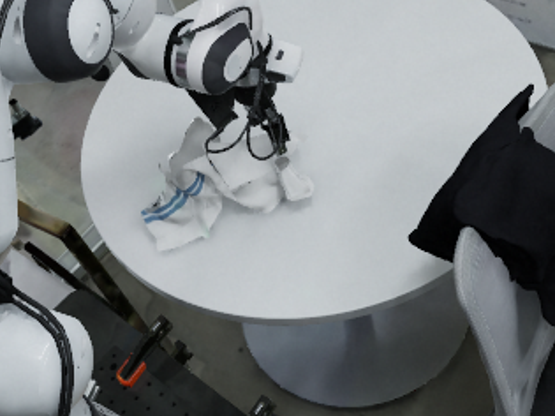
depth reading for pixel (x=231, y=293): 141 centimetres.
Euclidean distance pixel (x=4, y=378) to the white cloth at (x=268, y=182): 76 centimetres.
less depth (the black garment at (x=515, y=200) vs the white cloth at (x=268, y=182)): The black garment.
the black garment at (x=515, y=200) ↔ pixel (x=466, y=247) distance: 11 centimetres.
